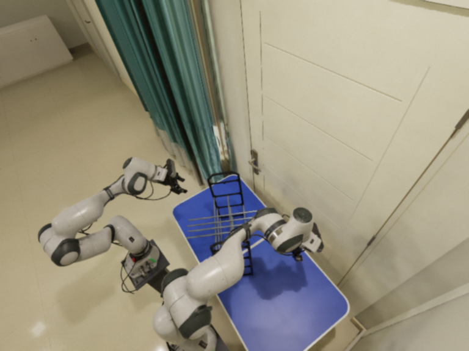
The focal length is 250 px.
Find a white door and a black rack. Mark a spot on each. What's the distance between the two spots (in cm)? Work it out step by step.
White door: pixel (387, 28), depth ≈ 66.6 cm
Black rack: pixel (225, 182), depth ≈ 142.4 cm
Difference across the image ≈ 63.4 cm
Depth difference = 142.4 − 66.6 = 75.8 cm
Distance = √(difference across the image² + depth difference²) = √(63.4² + 75.8²) = 98.8 cm
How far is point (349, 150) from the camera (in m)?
1.01
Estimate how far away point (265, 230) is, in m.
0.90
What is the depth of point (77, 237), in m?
2.64
